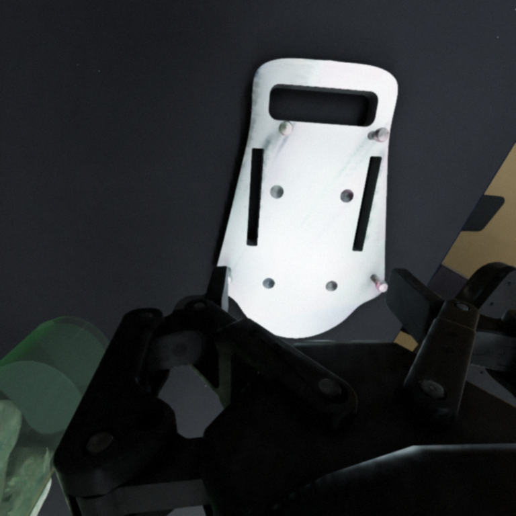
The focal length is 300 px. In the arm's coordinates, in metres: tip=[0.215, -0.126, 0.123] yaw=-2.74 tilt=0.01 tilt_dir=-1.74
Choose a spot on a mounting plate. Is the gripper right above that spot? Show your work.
Mounting plate: pixel (299, 261)
Where the gripper would land: (279, 216)
Error right in the picture ≈ 0.025 m
Error up in the picture ≈ -0.050 m
Picture right, in the arm's axes = (cos(yaw), sin(yaw)) = (cos(-2.74), sin(-2.74)) = (-0.920, -0.391)
Picture up, in the arm's axes = (-sin(yaw), cos(yaw)) = (0.391, -0.920)
Move = error right × picture right + error up × picture up = 0.025 × (-0.920, -0.391) + (-0.050) × (0.391, -0.920) = (-0.043, 0.036) m
Goal = tip + move = (0.215, -0.126) + (-0.043, 0.036) = (0.172, -0.090) m
Distance to move = √((-0.043)² + 0.036²) = 0.056 m
Lined up (within 0.02 m)? 0.056 ≥ 0.02, so no
